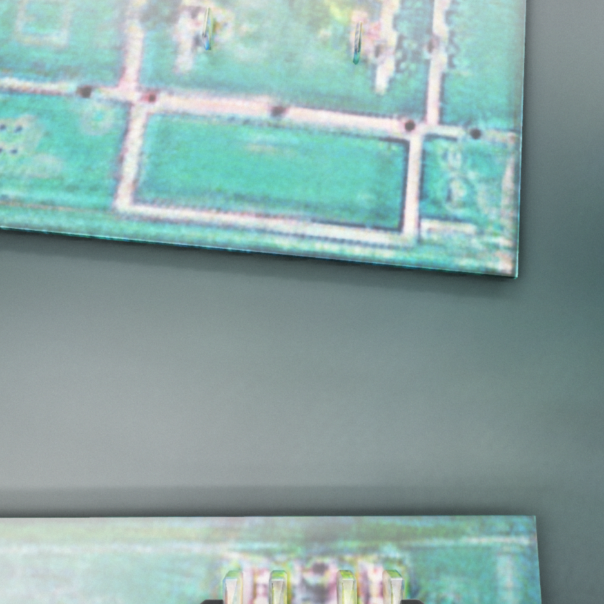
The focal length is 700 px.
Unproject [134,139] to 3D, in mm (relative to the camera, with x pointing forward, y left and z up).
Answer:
(147, 35, 34)

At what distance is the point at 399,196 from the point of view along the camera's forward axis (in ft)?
0.479

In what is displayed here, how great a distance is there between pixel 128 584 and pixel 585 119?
13.3cm

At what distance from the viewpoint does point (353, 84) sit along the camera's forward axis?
151 mm

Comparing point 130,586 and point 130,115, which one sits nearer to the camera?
point 130,586

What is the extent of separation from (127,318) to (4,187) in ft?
0.123

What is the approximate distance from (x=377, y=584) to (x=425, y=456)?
3.0 centimetres

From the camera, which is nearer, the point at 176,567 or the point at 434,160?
the point at 176,567

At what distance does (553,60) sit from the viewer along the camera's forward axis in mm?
158

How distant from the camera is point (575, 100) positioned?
15.6cm

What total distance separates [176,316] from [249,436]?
0.029 metres

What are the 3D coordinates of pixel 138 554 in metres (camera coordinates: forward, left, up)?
(0.120, 0.028, -0.043)

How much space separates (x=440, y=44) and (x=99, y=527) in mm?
120

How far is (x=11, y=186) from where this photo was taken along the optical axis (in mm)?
145

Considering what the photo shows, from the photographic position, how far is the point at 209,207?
145 mm

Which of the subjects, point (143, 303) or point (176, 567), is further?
point (143, 303)

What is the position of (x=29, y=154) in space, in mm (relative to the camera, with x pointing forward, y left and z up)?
(146, 57, 31)

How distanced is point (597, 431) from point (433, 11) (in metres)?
0.097

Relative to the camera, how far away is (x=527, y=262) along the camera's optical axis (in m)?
0.149

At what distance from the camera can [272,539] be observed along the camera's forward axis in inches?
4.74

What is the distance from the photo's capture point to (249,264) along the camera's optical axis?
14.7 cm
